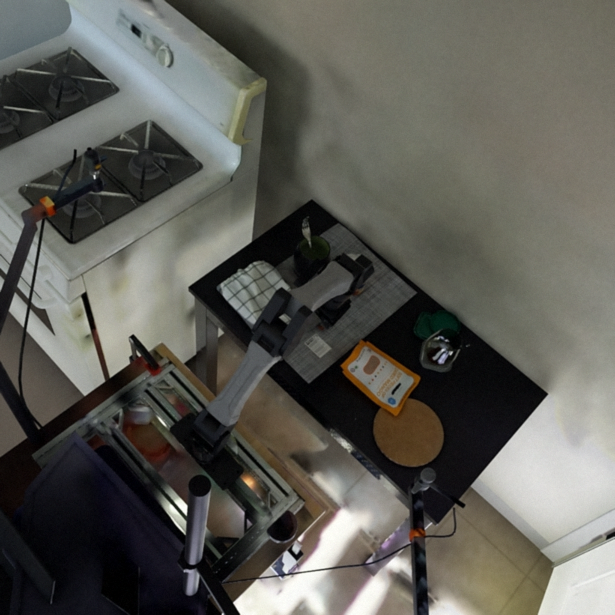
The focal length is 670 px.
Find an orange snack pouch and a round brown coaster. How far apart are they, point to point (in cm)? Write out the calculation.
Orange snack pouch: pixel (385, 387), depth ~ 175.5 cm
Round brown coaster: pixel (420, 428), depth ~ 171.4 cm
Gap across the image ~ 13.2 cm
Depth gap = 175.5 - 171.4 = 4.1 cm
Distance = sqrt(gap across the image**2 + depth gap**2) = sqrt(13.2**2 + 4.1**2) = 13.8 cm
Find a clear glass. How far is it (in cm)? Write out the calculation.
Pixel: (432, 351)
Opposite edges: (433, 365), (451, 328)
Apparent span = sqrt((451 - 433)**2 + (365 - 328)**2) = 41 px
Physical span ~ 11.0 cm
Distance = focal length * physical span / apparent span = 670 * 11.0 / 41 = 179.8 cm
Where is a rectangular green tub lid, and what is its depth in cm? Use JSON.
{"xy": [424, 330], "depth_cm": 188.1}
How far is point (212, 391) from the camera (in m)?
2.403
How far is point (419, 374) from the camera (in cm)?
180.9
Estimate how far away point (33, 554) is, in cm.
122.8
